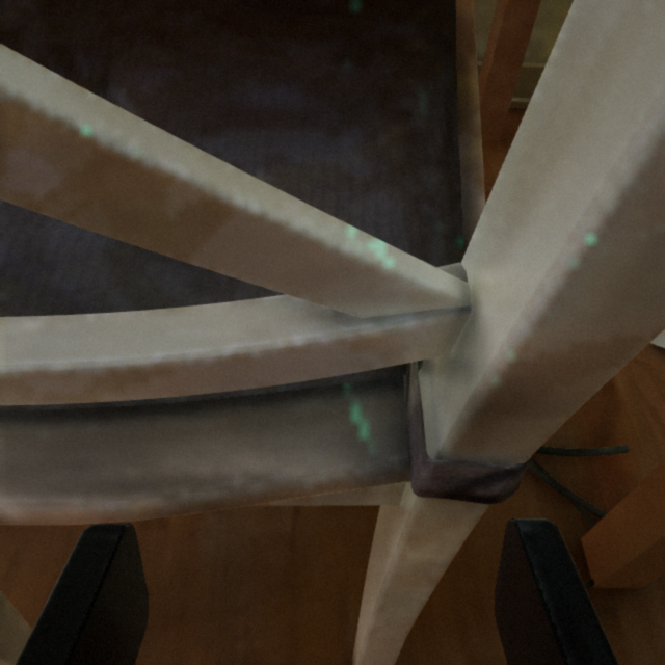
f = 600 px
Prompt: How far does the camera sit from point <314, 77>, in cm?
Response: 34.4 centimetres.

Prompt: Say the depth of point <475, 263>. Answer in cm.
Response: 16.6 centimetres.

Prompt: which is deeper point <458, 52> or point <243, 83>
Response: Point <458, 52>.

